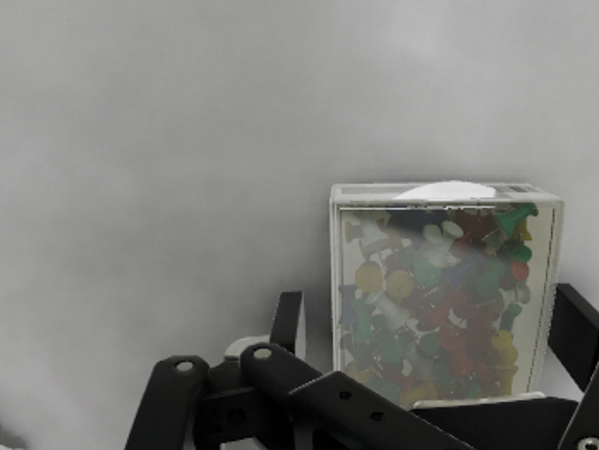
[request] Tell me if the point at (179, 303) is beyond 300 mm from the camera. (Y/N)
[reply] N
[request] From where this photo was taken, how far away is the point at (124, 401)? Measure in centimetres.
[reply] approximately 18.1 cm
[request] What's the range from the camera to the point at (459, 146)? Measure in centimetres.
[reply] approximately 14.6 cm
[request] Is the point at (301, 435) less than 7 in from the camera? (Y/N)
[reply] Y
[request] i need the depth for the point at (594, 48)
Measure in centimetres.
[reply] approximately 13.3 cm
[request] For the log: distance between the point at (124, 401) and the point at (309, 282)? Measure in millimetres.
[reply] approximately 94 mm
